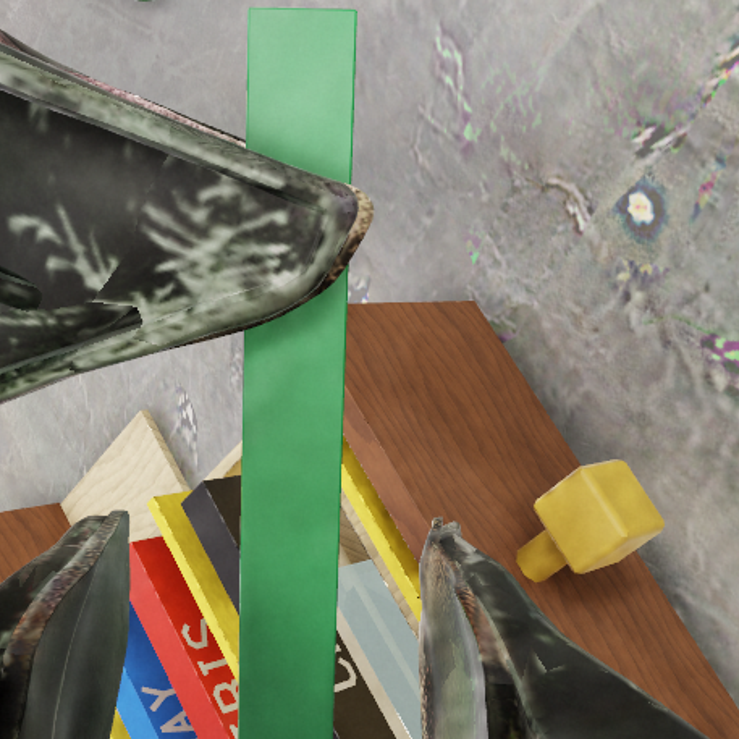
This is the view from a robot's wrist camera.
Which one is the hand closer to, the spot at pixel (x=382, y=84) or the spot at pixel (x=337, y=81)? The spot at pixel (x=337, y=81).
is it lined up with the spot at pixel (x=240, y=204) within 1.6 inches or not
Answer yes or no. Yes.
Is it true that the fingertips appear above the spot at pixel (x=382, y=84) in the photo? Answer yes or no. No.
